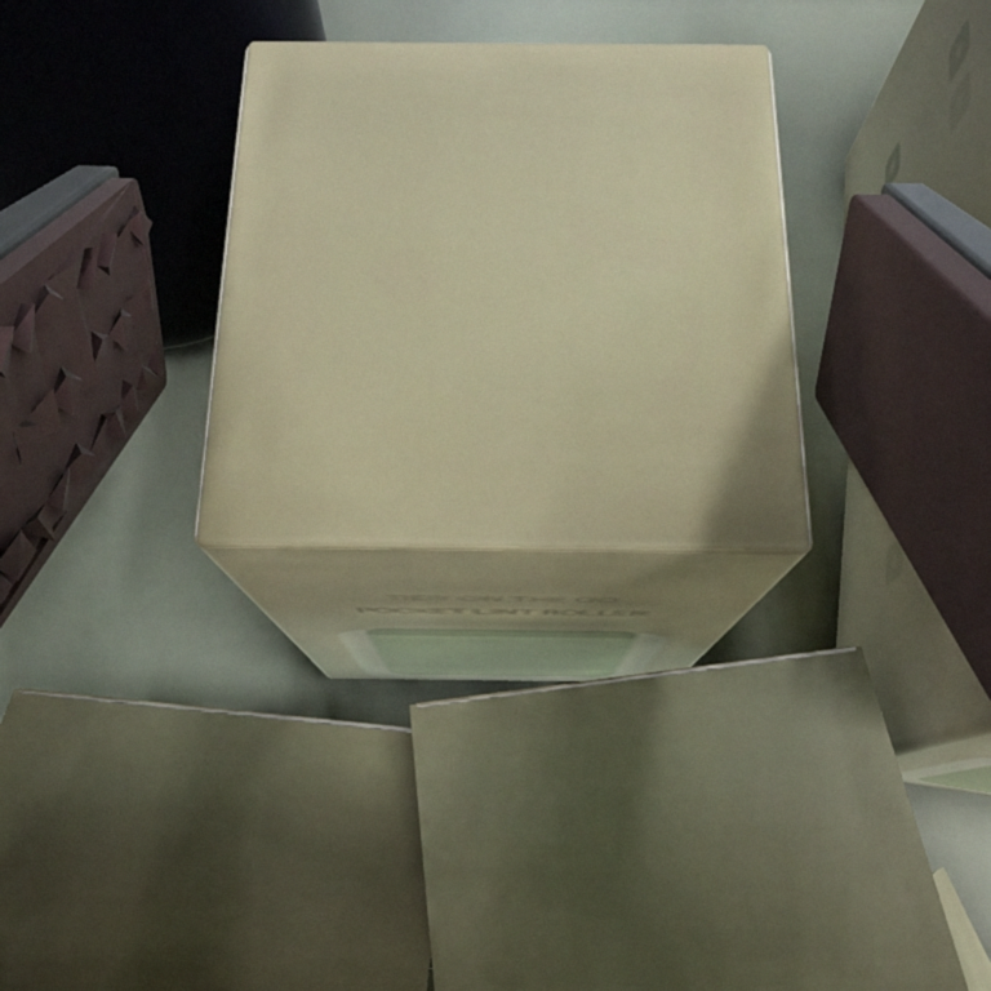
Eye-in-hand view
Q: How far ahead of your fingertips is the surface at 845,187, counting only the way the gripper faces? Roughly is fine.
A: 8 centimetres
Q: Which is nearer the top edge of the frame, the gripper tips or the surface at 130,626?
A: The gripper tips
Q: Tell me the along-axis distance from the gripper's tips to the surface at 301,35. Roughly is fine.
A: 5 centimetres
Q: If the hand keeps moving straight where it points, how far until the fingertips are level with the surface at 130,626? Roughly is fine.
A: 3 centimetres
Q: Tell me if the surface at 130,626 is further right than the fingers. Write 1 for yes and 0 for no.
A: 0
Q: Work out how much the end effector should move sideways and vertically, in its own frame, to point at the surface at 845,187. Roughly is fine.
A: Right: 5 centimetres, then down: 1 centimetre
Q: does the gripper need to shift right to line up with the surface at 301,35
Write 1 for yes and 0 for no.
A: 0
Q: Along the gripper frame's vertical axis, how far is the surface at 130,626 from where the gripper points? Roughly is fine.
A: Down: 6 centimetres
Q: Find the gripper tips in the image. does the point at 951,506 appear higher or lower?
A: Lower
